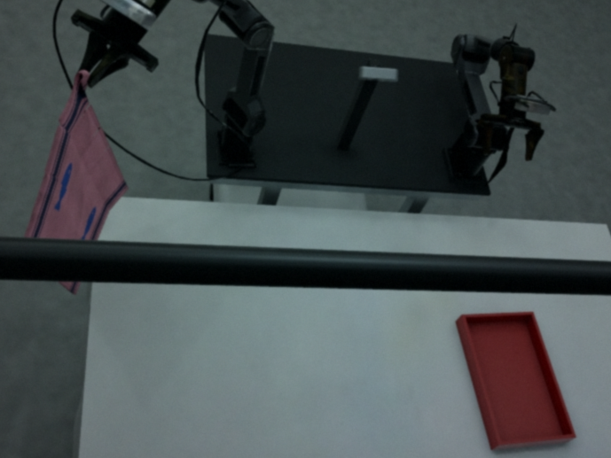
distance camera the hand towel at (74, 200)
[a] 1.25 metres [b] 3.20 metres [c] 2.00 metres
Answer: [a] 1.25 metres
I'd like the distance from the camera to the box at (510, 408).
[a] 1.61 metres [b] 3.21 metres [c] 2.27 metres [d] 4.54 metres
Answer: [a] 1.61 metres
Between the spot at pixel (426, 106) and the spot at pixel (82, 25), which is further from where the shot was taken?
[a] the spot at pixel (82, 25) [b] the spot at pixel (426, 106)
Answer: [b] the spot at pixel (426, 106)
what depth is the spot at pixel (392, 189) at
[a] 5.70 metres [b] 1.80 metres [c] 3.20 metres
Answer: [b] 1.80 metres
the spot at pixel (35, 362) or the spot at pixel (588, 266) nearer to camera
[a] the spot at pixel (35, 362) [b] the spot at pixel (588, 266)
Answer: [b] the spot at pixel (588, 266)
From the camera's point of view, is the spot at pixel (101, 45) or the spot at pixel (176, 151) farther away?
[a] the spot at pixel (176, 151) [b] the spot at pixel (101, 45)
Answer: [a] the spot at pixel (176, 151)
